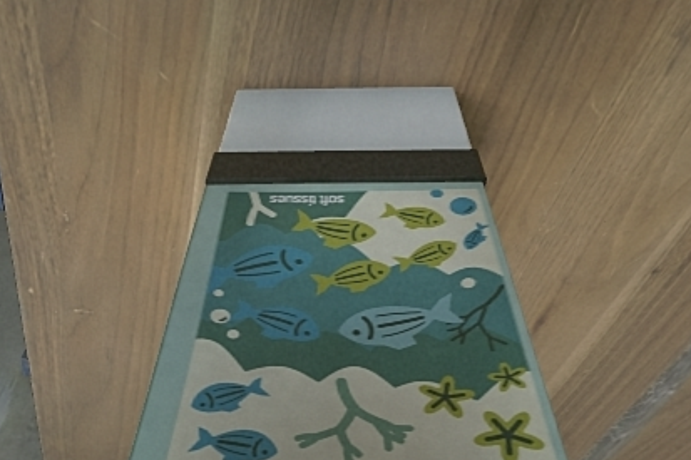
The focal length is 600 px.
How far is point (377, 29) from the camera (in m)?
0.282
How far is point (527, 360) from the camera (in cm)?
17.3
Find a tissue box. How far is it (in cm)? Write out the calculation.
Pixel: (301, 393)
Edge pixels: (157, 353), (558, 428)
Apparent span = sqrt((558 - 157)^2 + (428 - 353)^2) = 408 px
Physical span ≈ 11.5 cm
Distance from the camera = focal length * physical span / apparent span = 600 * 11.5 / 408 = 16.9 cm
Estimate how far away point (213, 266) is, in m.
0.210
